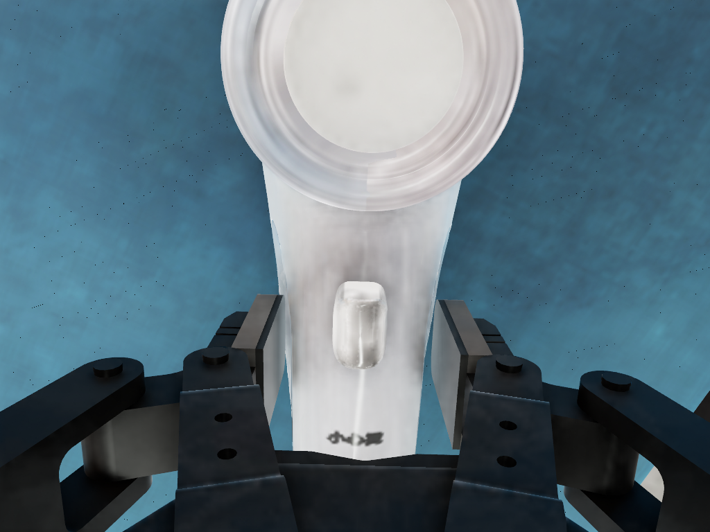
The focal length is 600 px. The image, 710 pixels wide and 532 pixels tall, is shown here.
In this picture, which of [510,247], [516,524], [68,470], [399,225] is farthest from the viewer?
[68,470]

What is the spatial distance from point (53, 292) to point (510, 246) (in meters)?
0.182

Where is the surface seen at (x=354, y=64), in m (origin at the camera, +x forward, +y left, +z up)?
(0.099, 0.000, 0.033)

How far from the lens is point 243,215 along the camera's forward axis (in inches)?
9.09

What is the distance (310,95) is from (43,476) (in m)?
0.072

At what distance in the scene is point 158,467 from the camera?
0.110m

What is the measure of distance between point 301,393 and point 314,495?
0.067 m

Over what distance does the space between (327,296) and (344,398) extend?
0.025m

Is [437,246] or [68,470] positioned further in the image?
[68,470]

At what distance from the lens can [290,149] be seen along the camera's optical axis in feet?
0.366

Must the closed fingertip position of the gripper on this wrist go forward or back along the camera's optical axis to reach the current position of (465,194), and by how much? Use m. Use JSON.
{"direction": "forward", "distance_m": 0.075}

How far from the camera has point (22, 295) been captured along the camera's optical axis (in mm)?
239

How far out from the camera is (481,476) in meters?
0.074

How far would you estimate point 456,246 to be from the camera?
0.236 metres

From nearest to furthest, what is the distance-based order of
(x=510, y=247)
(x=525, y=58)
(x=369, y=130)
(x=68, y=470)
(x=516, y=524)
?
(x=516, y=524)
(x=369, y=130)
(x=525, y=58)
(x=510, y=247)
(x=68, y=470)

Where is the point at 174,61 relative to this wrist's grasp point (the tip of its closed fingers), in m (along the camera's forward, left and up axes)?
(0.059, 0.065, 0.092)

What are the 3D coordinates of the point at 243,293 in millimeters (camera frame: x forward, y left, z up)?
(240, 45, -11)

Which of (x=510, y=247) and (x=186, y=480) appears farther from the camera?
(x=510, y=247)

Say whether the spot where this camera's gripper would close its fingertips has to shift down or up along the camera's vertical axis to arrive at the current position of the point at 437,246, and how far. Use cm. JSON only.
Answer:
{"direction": "up", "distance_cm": 2.4}

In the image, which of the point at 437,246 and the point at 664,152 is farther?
the point at 664,152

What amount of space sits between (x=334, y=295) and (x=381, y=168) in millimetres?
36

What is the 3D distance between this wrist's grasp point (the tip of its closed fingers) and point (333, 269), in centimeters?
2.9

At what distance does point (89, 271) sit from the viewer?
0.236 metres

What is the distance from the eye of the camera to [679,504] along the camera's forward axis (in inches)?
3.51

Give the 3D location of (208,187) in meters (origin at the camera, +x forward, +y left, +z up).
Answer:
(0.227, 0.056, 0.030)

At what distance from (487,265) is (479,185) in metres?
0.033

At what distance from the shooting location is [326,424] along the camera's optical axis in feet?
0.466
